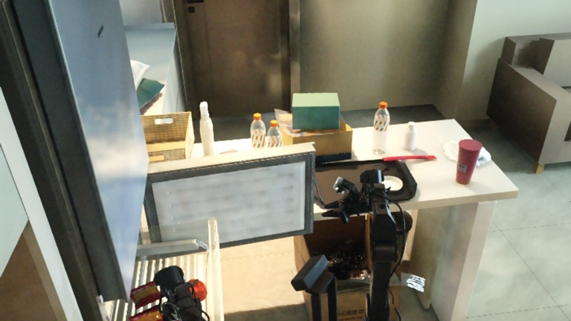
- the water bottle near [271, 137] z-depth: 2.08 metres
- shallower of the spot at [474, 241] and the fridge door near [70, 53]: the fridge door near [70, 53]
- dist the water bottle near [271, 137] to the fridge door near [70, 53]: 1.29 metres
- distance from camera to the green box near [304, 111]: 2.13 metres
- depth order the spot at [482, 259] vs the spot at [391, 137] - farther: the spot at [482, 259]
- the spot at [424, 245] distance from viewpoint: 2.46 metres
